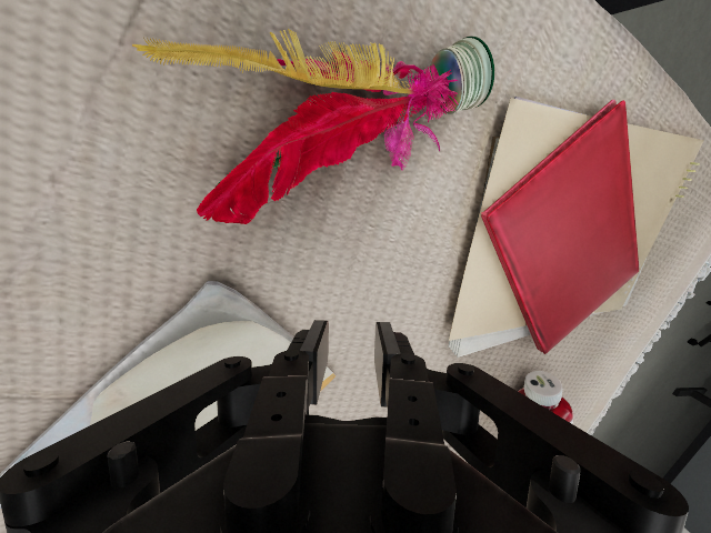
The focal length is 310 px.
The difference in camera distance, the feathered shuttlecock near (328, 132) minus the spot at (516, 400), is 8 cm.
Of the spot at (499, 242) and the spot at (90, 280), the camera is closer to the spot at (90, 280).
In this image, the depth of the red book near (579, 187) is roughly 28 cm.
